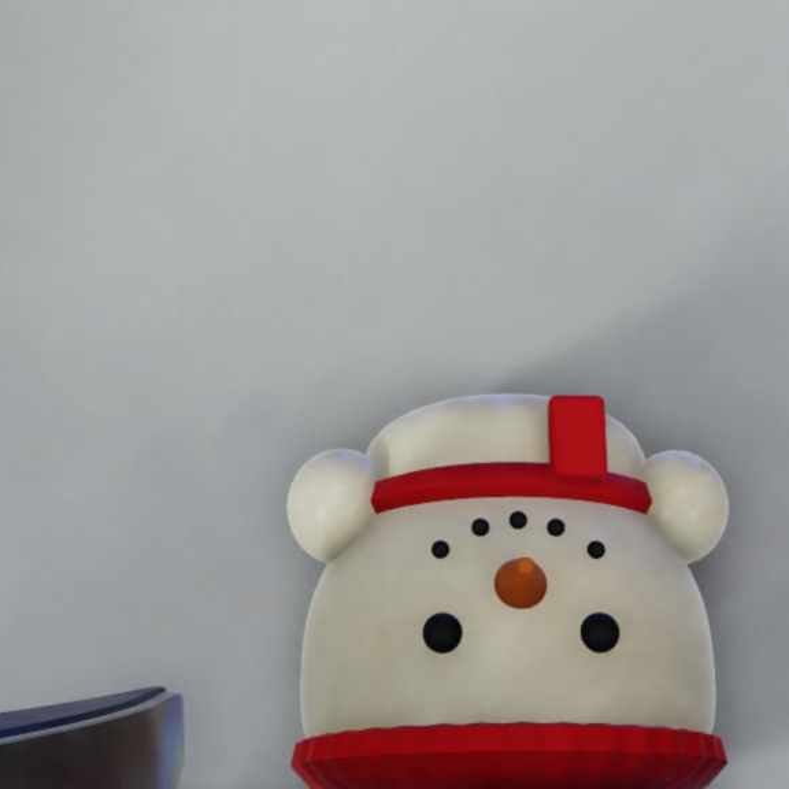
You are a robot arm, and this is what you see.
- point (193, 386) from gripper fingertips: 7.3 centimeters.
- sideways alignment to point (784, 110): Right 4.0 centimeters.
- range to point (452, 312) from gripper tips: 6.6 centimeters.
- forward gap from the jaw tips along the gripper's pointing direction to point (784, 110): 5.6 centimeters.
